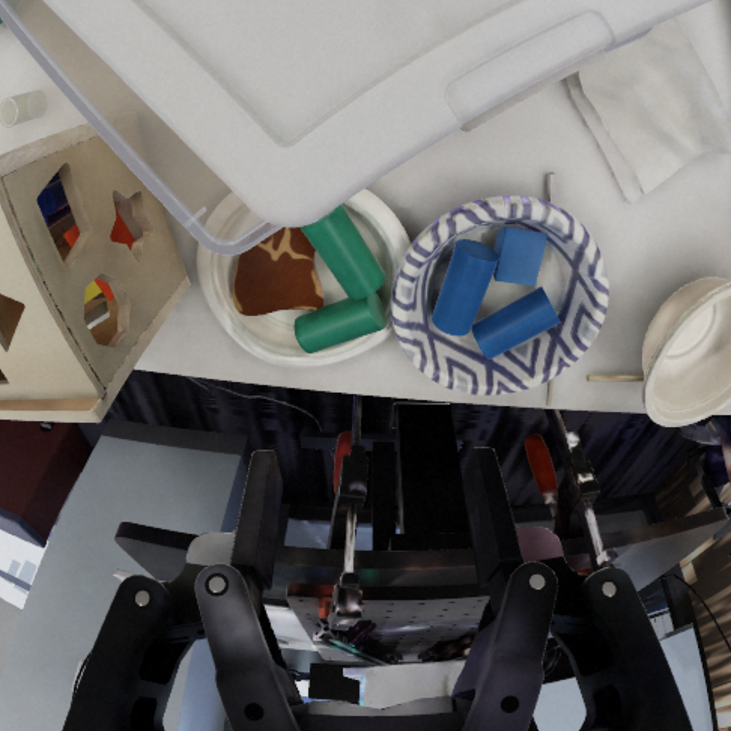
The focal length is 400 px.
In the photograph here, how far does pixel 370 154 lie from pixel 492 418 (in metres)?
1.485

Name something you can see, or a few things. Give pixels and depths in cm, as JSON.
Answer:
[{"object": "white bowl", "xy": [712, 349], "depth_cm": 28.6}, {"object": "green cylinder", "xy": [319, 327], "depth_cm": 26.9}, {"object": "blue cylinder", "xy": [477, 257], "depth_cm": 22.7}]

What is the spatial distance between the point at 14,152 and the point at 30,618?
159.6 cm

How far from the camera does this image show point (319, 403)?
56.87 inches

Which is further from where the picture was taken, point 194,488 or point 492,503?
point 194,488

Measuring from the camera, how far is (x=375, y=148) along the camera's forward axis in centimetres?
10.4

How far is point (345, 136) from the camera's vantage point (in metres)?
0.102

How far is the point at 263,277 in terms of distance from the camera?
0.257 meters

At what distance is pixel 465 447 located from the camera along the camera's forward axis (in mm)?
1599

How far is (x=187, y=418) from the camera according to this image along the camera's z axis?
1.538 metres

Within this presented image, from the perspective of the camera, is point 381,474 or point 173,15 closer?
point 173,15

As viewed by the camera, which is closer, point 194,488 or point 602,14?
point 602,14

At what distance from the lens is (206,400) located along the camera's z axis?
4.786 feet

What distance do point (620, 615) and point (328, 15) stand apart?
171 mm

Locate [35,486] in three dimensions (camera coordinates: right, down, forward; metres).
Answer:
(-1.509, 0.566, 1.313)

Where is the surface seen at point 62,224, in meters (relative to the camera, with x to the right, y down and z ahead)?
(-0.223, -0.103, 0.219)

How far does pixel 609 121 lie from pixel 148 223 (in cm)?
30.5

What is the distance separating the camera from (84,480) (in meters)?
1.312
